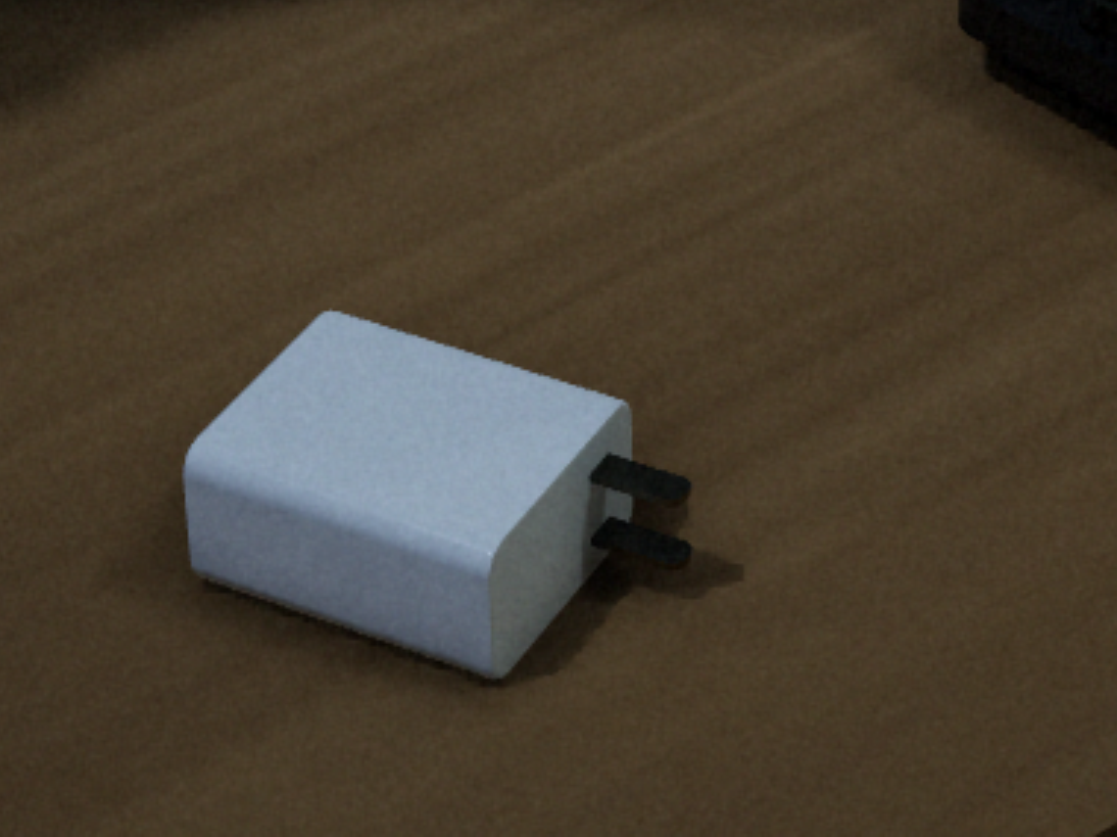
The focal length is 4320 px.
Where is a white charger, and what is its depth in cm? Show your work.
Location: (418, 500)
Opposite edges: (211, 424), (605, 555)
Apparent size = sqrt((605 - 211)^2 + (555 - 424)^2) = 415 px
Real size: about 6.6 cm
Distance = focal length * real size / apparent size = 4320 * 6.6 / 415 = 68.7 cm
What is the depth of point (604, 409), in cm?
68.7
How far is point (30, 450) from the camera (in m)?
0.73
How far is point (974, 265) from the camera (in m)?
0.77
